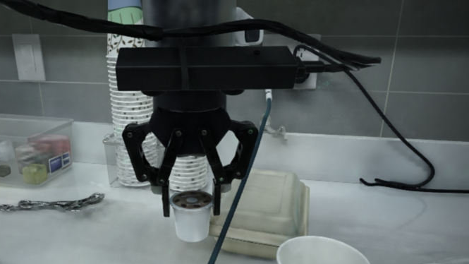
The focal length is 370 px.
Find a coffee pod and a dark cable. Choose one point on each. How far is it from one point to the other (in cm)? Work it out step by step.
Coffee pod: at (189, 209), depth ≈ 39.2 cm
Dark cable: at (219, 241), depth ≈ 44.7 cm
Gap across the image ≈ 6.0 cm
Depth gap = 44.7 − 39.2 = 5.5 cm
Straight-line distance = √(gap across the image² + depth gap²) = √(6.0² + 5.5²) = 8.1 cm
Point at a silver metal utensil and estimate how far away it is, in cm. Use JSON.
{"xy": [70, 204], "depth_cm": 70.0}
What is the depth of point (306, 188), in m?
0.684
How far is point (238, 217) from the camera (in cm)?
52.8
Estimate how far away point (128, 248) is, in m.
0.580
